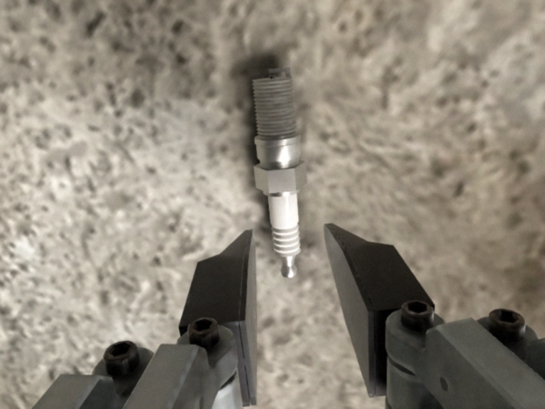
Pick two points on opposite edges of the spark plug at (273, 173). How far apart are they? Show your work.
Real size ≈ 1.8 cm
Opposite edges: (254, 175), (306, 170)
Size in the image = √((306 − 254)² + (175 − 170)²) = 52 px
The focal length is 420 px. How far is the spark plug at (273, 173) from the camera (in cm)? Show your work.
Distance = focal length × real size / size in the image = 420 × 1.8 / 52 = 14.5 cm
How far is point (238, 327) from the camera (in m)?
0.079
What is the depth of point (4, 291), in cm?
17.2
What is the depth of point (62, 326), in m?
0.178
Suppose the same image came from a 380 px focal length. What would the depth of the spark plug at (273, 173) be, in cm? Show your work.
Distance = focal length × real size / size in the image = 380 × 1.8 / 52 = 13.2 cm
